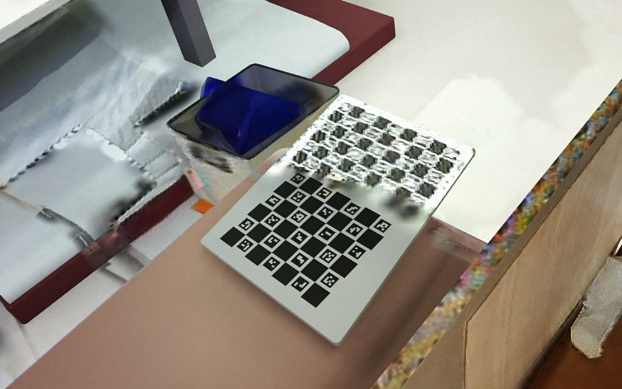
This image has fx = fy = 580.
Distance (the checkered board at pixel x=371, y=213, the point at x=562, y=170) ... 33.8 cm
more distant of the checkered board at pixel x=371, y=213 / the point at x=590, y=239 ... the checkered board at pixel x=371, y=213
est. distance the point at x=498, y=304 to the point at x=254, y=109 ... 126.5 cm
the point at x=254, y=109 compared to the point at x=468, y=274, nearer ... the point at x=468, y=274
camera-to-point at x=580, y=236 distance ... 33.6 cm
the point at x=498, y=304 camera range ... 25.7 cm
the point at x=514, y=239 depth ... 23.6 cm
